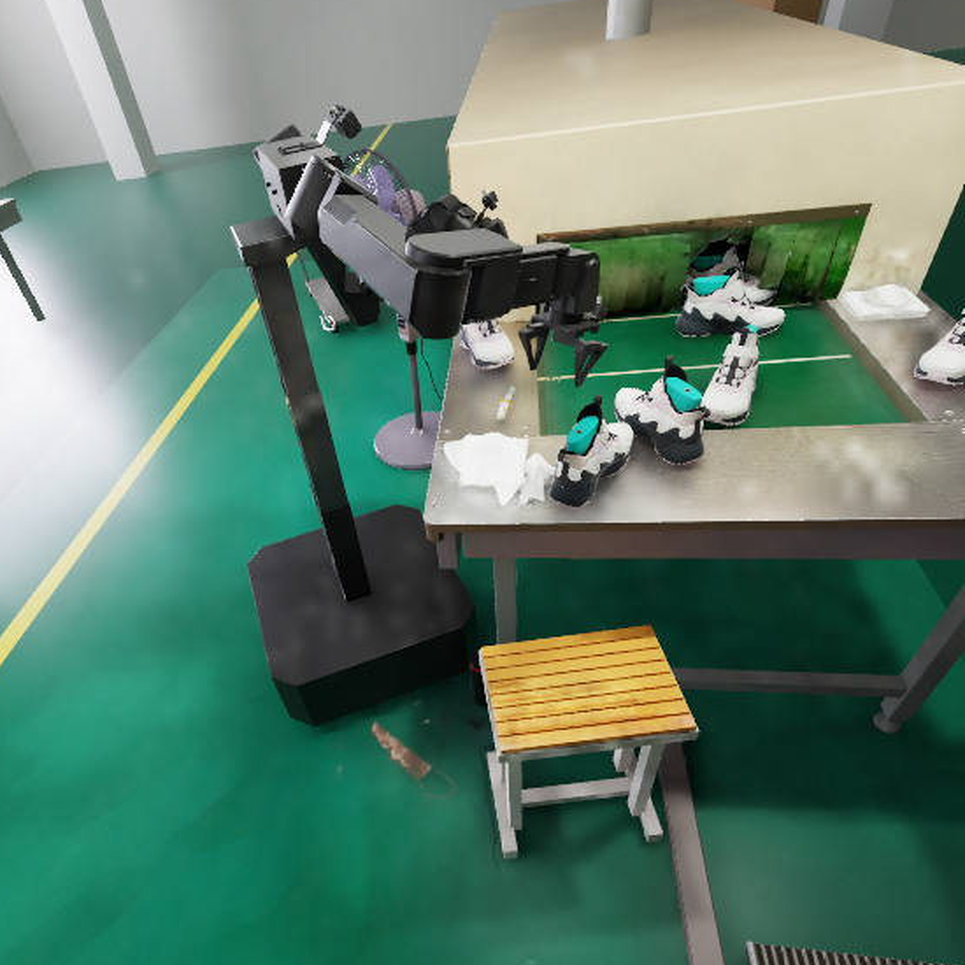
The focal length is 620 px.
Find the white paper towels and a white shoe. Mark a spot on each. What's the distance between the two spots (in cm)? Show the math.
White paper towels: at (493, 469), depth: about 131.3 cm
White shoe: at (741, 367), depth: about 139.1 cm
Offset in the image plane: about 61.2 cm
Depth offset = 139.1 - 131.3 = 7.8 cm
Straight-line distance = sqrt(offset in the image plane^2 + depth offset^2) = sqrt(61.2^2 + 7.8^2) = 61.7 cm
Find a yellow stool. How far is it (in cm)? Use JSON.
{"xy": [567, 702], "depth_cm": 122.3}
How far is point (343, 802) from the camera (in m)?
1.672
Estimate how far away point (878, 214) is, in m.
1.553
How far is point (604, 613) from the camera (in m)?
2.017
